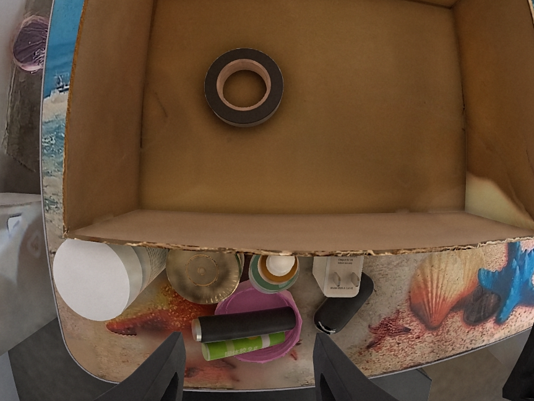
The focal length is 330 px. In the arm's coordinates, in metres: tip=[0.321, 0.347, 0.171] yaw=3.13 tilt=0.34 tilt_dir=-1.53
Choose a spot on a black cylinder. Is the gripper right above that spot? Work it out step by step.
Black cylinder: at (264, 323)
Spot straight below the gripper: (253, 276)
Offset right in the picture ≈ 0.008 m
Offset up in the picture ≈ -0.050 m
Picture right, in the arm's axes = (cos(yaw), sin(yaw)) = (cos(3.13), sin(3.13)) = (-1.000, 0.012)
Picture up, in the arm's axes = (-sin(yaw), cos(yaw)) = (-0.012, -1.000)
Move = offset right × picture right + offset up × picture up = 0.008 × (-1.000, 0.012) + (-0.050) × (-0.012, -1.000) = (-0.007, 0.050) m
New position = tip + move = (0.321, 0.347) + (-0.007, 0.050) = (0.314, 0.397) m
Length of the move = √((-0.007)² + 0.050²) = 0.050 m
Lined up (within 0.02 m)? 0.050 ≥ 0.02, so no
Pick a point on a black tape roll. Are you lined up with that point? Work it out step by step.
Black tape roll: at (230, 116)
Spot straight below the gripper: (253, 276)
Offset right in the picture ≈ -0.017 m
Offset up in the picture ≈ 0.103 m
Picture right, in the arm's axes = (cos(yaw), sin(yaw)) = (cos(3.13), sin(3.13)) = (-1.000, 0.012)
Picture up, in the arm's axes = (-sin(yaw), cos(yaw)) = (-0.012, -1.000)
Move = offset right × picture right + offset up × picture up = -0.017 × (-1.000, 0.012) + 0.103 × (-0.012, -1.000) = (0.016, -0.103) m
New position = tip + move = (0.321, 0.347) + (0.016, -0.103) = (0.337, 0.244) m
Length of the move = √(0.016² + (-0.103)²) = 0.104 m
Lined up (within 0.02 m)? 0.104 ≥ 0.02, so no
